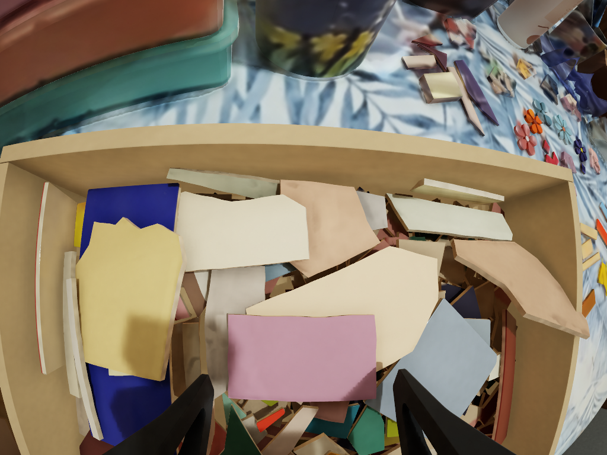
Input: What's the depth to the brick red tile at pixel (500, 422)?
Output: about 5.6 inches
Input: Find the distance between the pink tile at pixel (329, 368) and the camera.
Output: about 4.9 inches
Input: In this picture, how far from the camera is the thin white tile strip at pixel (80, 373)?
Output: about 4.6 inches
